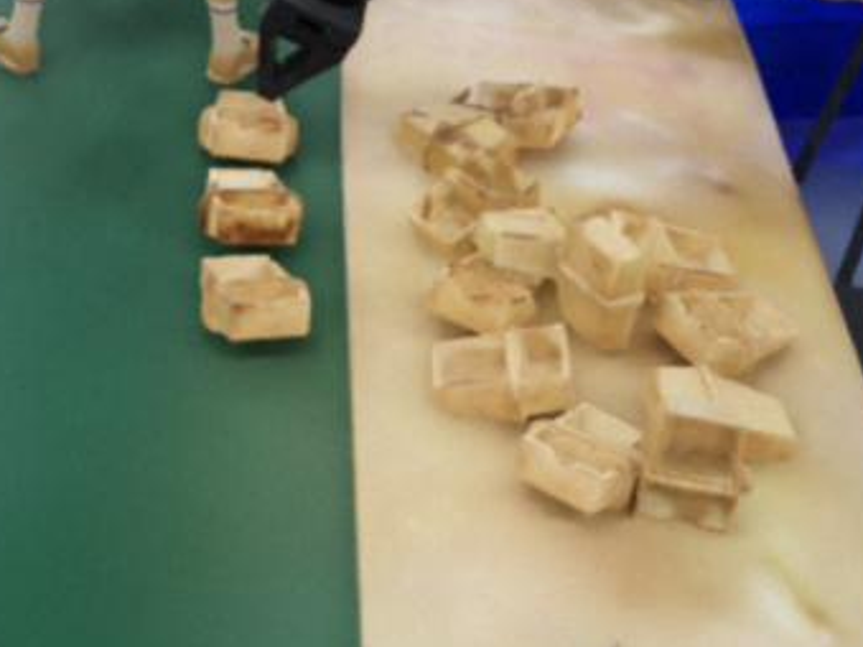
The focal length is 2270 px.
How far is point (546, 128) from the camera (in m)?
1.686
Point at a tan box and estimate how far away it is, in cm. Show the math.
Pixel: (744, 322)
Edges: (687, 290), (758, 361)
Span in the image = √((758 - 687)² + (361 - 290)²) = 100 px
Actual span ≈ 6.8 cm
Depth = focal length × actual span / span in the image = 2270 × 6.8 / 100 = 154.4 cm
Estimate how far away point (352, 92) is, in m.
1.776
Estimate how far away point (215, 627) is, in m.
1.300
